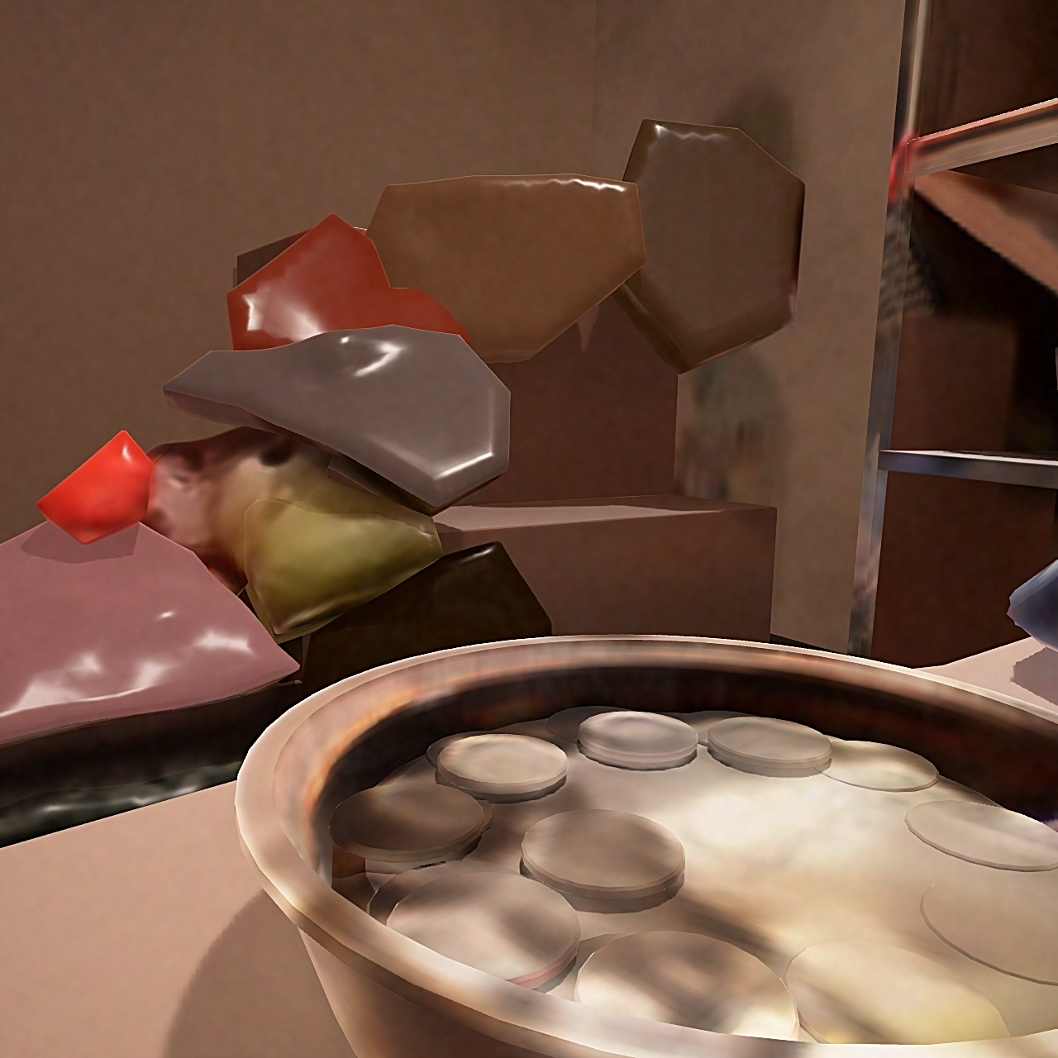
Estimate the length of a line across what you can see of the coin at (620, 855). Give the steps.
Physical span: about 2.4 cm
Endpoints: (521, 855), (685, 855)
Span in pixels = 685 - 521 = 164 px
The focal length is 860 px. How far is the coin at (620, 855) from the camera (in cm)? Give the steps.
Distance = focal length * physical span / span in pixels = 860 * 2.4 / 164 = 12.6 cm
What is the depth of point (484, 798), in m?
0.153
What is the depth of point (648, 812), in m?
0.150
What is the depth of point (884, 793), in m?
0.160
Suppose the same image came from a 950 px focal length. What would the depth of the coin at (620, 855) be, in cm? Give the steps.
Distance = focal length * physical span / span in pixels = 950 * 2.4 / 164 = 13.9 cm
